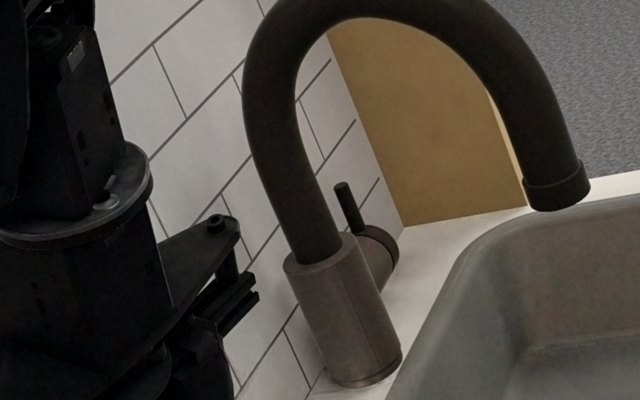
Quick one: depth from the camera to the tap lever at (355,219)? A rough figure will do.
approx. 64 cm

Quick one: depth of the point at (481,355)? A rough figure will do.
approx. 66 cm

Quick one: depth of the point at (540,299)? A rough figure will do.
approx. 70 cm

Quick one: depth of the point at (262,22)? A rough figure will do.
approx. 55 cm

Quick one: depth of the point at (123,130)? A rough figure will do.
approx. 54 cm

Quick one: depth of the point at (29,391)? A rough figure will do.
approx. 31 cm

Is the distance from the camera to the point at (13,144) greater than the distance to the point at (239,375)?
no

